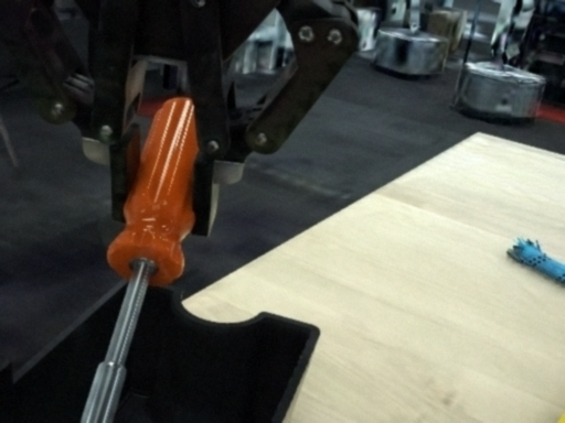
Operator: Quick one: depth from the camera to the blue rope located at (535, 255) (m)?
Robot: 0.523
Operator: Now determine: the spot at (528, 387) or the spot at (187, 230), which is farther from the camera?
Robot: spot at (528, 387)
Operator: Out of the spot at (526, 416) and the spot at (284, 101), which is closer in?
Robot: spot at (284, 101)
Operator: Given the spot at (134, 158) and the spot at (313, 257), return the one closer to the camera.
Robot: spot at (134, 158)
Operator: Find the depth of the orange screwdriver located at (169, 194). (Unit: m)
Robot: 0.269
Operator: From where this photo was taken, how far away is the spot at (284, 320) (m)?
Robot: 0.302
